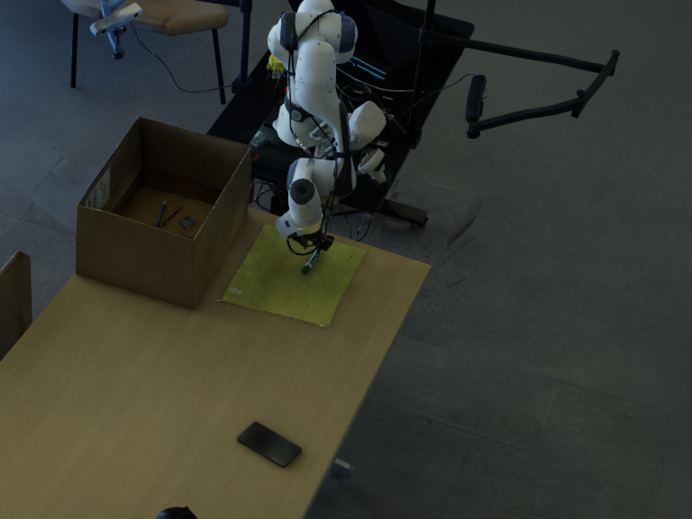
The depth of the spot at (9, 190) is 17.8 feet.
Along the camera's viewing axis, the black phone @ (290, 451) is 11.8 feet out.
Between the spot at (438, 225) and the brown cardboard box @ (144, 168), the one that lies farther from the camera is the spot at (438, 225).
